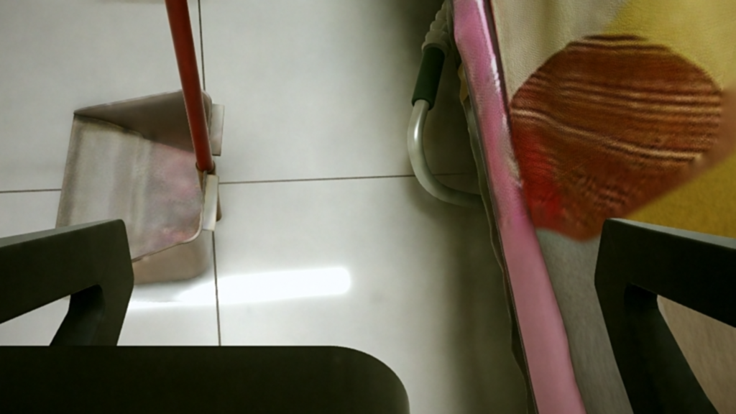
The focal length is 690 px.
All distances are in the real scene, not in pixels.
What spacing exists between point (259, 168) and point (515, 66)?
1.494 ft

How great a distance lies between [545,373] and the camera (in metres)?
0.601

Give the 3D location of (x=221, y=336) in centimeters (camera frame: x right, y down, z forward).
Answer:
(-19.0, 16.8, 89.0)

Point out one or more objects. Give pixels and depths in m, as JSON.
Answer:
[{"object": "dustpan", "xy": [150, 183], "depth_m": 0.940}]

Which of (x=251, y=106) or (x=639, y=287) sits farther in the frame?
(x=251, y=106)

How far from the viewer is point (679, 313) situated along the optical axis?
474 millimetres

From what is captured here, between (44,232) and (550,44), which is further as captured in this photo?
(550,44)

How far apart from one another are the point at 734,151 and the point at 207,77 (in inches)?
30.14

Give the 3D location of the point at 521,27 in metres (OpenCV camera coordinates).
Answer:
(0.144, -0.168, 0.645)

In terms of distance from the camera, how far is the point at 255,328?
90.4cm

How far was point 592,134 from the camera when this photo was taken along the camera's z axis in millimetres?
549

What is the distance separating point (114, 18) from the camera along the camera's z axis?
1.022 metres

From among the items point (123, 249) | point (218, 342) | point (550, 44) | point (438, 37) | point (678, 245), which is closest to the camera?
point (678, 245)

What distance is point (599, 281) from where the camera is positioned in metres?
0.130

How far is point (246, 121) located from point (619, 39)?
60.8 cm

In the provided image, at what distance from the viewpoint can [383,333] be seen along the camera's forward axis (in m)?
0.940

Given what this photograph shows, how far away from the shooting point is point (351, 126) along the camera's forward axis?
104.5cm

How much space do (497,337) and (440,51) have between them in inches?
16.66
